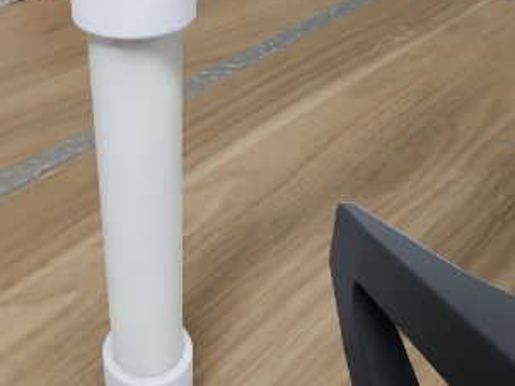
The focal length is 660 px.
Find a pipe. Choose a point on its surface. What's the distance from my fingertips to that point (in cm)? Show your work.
Where the fingertips would meet: pixel (121, 229), depth ≈ 12.3 cm
Pipe: pixel (154, 294), depth ≈ 21.4 cm
Forward = object depth - fingertip depth = 21.4 - 12.3 = 9.1 cm
Right of the fingertips ≈ 0.5 cm
Down from the fingertips ≈ 3.7 cm
Total distance = √(forward² + right² + down²) = √(9.1² + 0.5² + 3.7²) = 9.8 cm
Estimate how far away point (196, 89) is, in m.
0.506
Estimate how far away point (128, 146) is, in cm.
18.5
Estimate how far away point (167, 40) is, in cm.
17.2
